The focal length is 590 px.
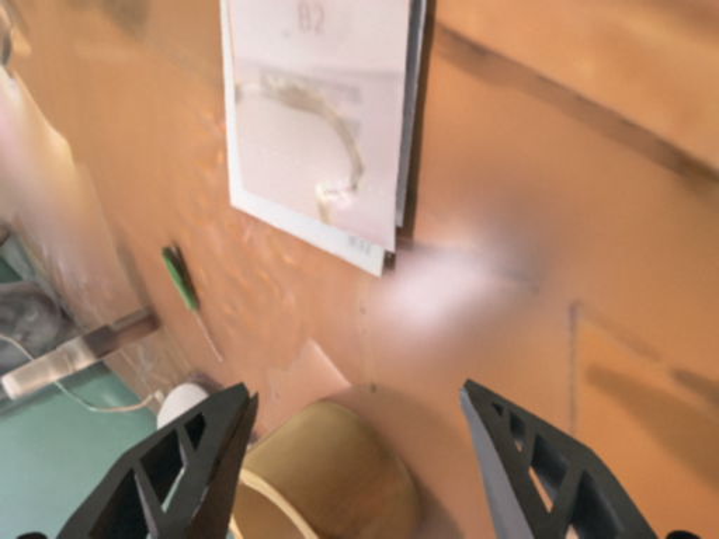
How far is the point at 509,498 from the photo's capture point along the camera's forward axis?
0.381 feet

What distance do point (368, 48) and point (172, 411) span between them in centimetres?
32.4

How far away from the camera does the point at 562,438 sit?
132 millimetres

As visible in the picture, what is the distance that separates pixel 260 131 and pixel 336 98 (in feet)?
0.172

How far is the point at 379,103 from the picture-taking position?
0.221 metres

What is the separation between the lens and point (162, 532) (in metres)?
0.107

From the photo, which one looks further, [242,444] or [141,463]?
[242,444]

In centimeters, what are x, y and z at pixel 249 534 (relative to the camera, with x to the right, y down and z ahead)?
(-6.3, 15.1, 33.4)

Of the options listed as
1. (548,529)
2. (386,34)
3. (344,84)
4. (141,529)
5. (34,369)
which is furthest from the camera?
(34,369)

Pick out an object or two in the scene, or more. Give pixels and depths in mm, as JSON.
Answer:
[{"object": "green screwdriver", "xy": [177, 277], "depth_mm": 386}, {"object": "small spray bottle", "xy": [76, 358], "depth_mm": 407}]

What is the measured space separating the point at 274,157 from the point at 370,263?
0.067m

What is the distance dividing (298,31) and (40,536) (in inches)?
7.74

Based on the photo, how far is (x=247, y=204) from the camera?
0.306 metres

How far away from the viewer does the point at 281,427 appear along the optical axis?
326 mm

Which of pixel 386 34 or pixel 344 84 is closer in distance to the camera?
pixel 386 34

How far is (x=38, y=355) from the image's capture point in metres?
0.552

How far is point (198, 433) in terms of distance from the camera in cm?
14.5

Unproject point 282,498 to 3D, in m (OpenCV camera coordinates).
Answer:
(-0.036, 0.108, 0.276)
